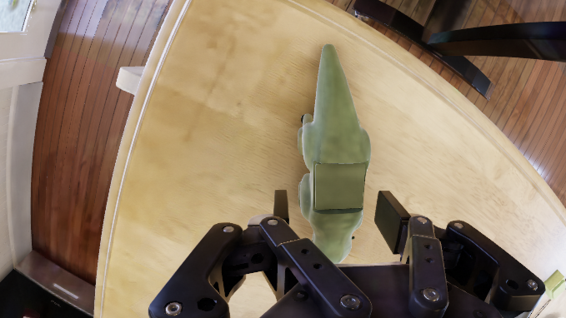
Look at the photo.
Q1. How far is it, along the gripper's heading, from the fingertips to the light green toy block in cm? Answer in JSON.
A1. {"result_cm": 3.5}

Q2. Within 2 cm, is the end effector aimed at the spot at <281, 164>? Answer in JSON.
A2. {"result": false}

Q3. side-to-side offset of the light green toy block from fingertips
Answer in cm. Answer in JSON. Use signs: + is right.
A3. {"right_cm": 36.5}

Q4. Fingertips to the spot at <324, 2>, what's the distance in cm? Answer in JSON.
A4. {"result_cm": 14.2}

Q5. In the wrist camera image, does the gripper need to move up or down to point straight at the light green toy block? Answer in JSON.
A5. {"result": "down"}

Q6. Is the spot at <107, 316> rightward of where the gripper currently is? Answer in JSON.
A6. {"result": false}

